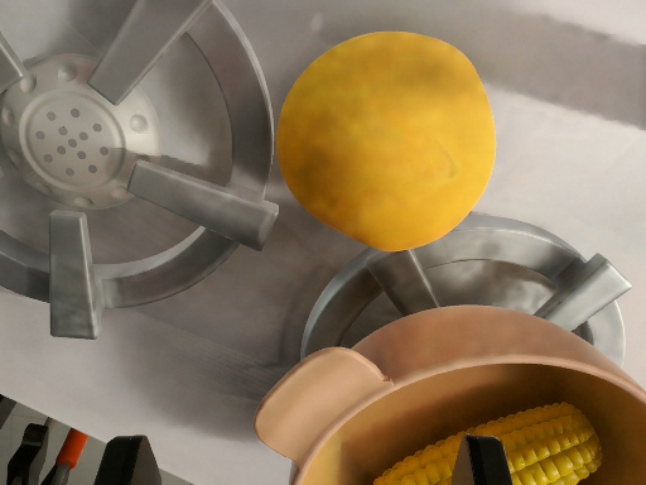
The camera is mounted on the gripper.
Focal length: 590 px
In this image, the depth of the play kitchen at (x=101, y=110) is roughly 190 millimetres.
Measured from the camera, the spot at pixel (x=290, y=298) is 234 millimetres away.
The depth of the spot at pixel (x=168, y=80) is 197 millimetres.
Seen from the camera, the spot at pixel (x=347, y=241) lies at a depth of 224 millimetres.
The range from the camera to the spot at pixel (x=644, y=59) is 198 millimetres.
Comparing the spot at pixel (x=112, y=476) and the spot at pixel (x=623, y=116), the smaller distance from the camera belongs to the spot at pixel (x=112, y=476).
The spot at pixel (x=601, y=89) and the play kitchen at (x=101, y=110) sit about 169 millimetres from each other.
